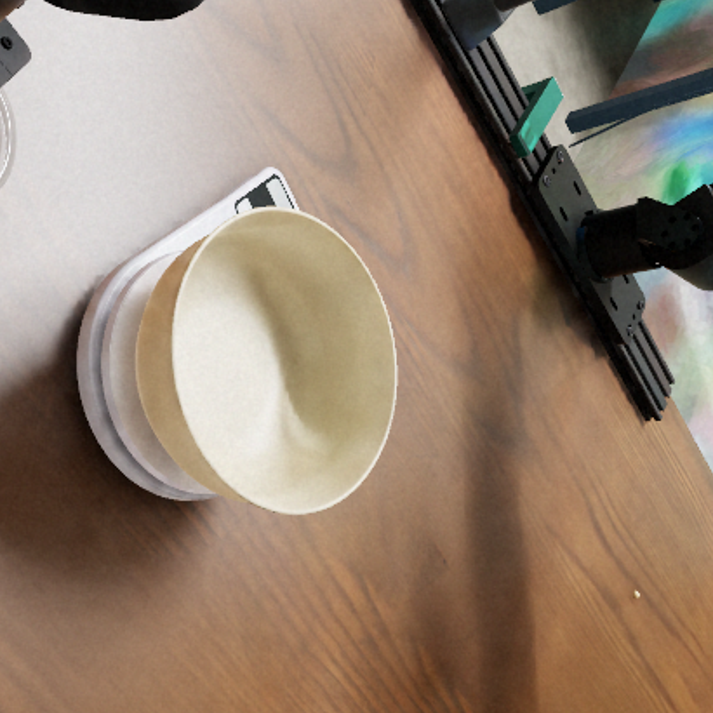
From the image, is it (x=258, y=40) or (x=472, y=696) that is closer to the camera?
(x=258, y=40)

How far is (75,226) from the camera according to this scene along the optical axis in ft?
1.884

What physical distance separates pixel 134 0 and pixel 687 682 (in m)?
0.986

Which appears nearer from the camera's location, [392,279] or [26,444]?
[26,444]

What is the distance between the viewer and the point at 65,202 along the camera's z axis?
0.571 metres

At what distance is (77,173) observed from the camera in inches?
22.80

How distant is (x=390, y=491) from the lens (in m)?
0.749

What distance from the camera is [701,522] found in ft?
3.698

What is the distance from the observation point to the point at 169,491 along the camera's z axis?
57.2 centimetres

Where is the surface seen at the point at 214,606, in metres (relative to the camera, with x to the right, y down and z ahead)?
(-0.088, 0.154, 0.618)

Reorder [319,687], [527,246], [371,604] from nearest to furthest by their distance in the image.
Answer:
[319,687]
[371,604]
[527,246]

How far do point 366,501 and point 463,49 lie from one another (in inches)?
15.56

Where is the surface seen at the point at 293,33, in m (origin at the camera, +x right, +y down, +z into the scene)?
(-0.046, -0.231, 0.725)

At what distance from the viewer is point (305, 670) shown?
2.188ft

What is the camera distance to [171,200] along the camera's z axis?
2.057ft

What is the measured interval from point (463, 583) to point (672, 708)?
0.377m

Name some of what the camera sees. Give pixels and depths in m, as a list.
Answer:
- cream bowl [247, 413]: 0.599 m

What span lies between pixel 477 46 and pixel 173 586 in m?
0.534
